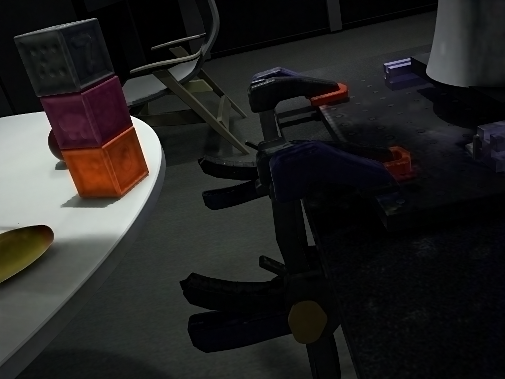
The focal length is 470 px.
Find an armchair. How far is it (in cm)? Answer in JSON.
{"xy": [184, 58], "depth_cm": 231.4}
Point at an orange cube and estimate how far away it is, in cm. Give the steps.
Position in the image: (127, 167)
Edge pixels: (72, 179), (143, 155)
Apparent size = √((143 − 72)² + (179 − 155)²) = 75 px
Real size ≈ 7.4 cm
Depth = focal length × real size ÷ apparent size = 470 × 7.4 ÷ 75 = 46.4 cm
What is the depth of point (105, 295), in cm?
161.9
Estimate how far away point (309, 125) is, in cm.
48.6
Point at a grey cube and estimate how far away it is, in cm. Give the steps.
Position in the image: (49, 55)
Edge pixels: (26, 70), (105, 45)
Apparent size = √((105 − 26)² + (70 − 45)²) = 83 px
Real size ≈ 7.5 cm
Depth = focal length × real size ÷ apparent size = 470 × 7.5 ÷ 83 = 42.5 cm
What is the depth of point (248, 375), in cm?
118.0
